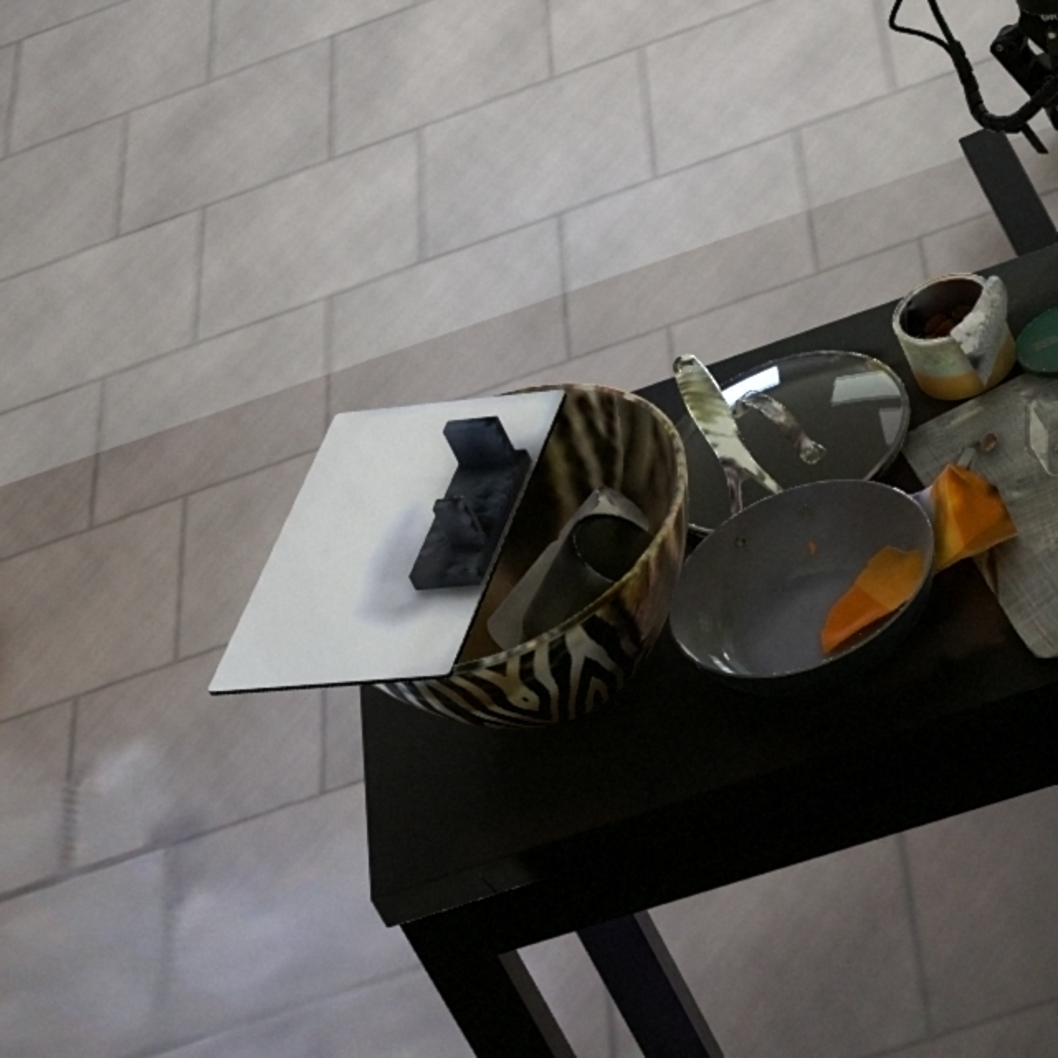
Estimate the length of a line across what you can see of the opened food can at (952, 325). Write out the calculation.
Actual span ≈ 10.0 cm
Opposite edges: (945, 274), (962, 398)
Apparent span = √((962 − 945)² + (398 − 274)²) = 125 px
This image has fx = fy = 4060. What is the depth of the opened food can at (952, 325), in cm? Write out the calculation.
Depth = focal length × actual span / apparent span = 4060 × 10.0 / 125 = 324.8 cm
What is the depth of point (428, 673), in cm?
286.2
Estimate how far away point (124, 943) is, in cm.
422.3
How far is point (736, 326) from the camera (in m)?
4.616
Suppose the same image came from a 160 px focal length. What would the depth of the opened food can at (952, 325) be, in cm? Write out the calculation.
Depth = focal length × actual span / apparent span = 160 × 10.0 / 125 = 12.8 cm
